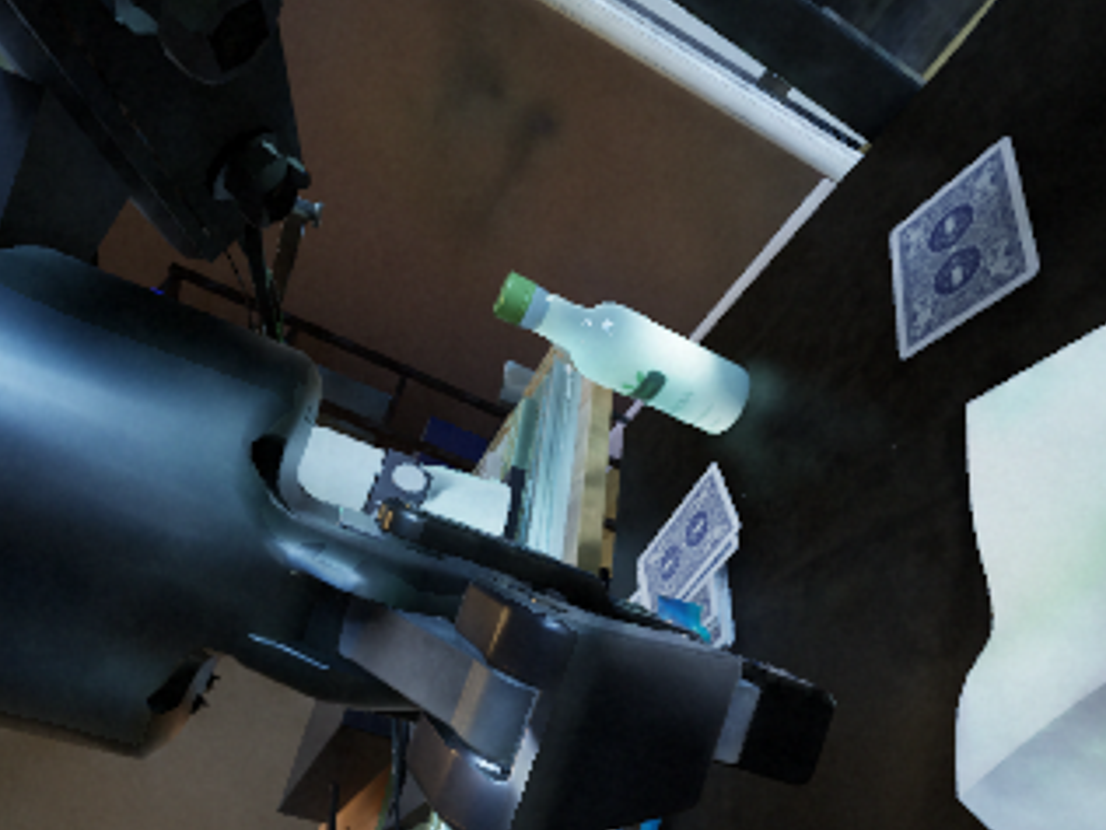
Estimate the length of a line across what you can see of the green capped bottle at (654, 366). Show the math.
Actual size ≈ 14.6 cm
Opposite edges: (530, 304), (741, 410)
Apparent size = √((741 − 530)² + (410 − 304)²) = 236 px
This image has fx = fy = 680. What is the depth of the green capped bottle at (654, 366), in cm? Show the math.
Distance = focal length × actual size / apparent size = 680 × 14.6 / 236 = 42.1 cm
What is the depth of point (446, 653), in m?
0.08
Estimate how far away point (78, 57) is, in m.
0.09
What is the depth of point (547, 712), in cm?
7.4
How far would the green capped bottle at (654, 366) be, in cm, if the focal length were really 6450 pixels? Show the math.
Distance = focal length × actual size / apparent size = 6450 × 14.6 / 236 = 399.0 cm
